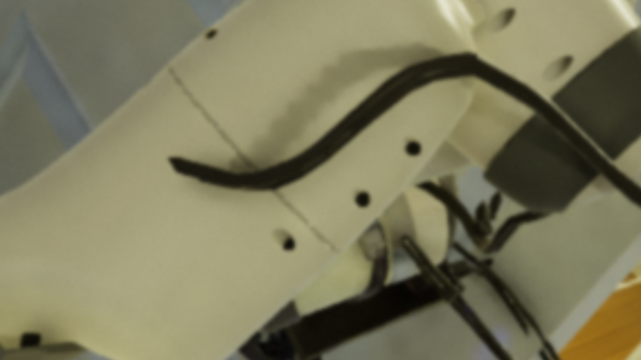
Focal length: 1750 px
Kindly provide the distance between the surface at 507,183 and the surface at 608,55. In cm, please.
7.5

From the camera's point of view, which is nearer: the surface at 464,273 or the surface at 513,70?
surface at 513,70

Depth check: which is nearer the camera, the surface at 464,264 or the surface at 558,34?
surface at 558,34

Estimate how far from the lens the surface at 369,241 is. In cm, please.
113.4

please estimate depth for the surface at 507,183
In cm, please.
79.7

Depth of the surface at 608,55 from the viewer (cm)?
76.9

